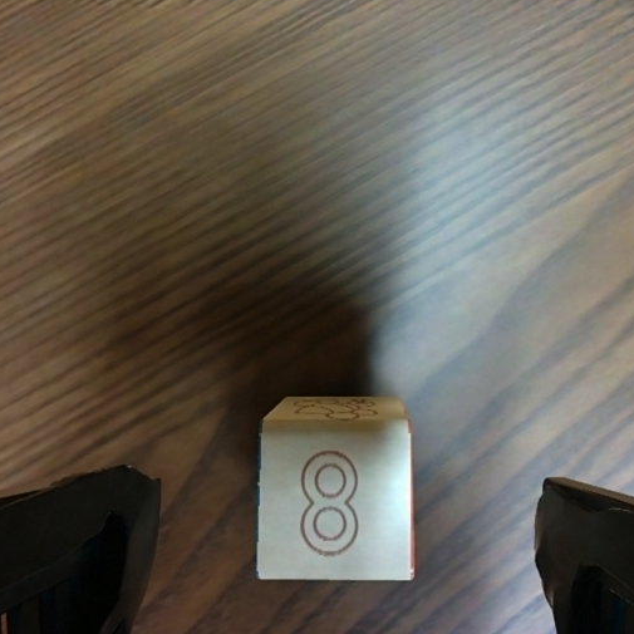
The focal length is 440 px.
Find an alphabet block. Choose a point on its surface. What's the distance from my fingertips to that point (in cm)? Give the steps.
Where the fingertips would meet: at (345, 514), depth ≈ 6.7 cm
Alphabet block: at (329, 515), depth ≈ 8.4 cm
Forward = object depth − fingertip depth = 8.4 − 6.7 = 1.7 cm
Right of the fingertips ≈ -0.4 cm
Down from the fingertips ≈ 0.9 cm
Straight-line distance = √(forward² + right² + down²) = √(1.7² + (-0.4)² + 0.9²) = 2.0 cm
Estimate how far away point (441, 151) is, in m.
0.123
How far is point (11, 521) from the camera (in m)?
0.041
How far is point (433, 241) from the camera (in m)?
0.120
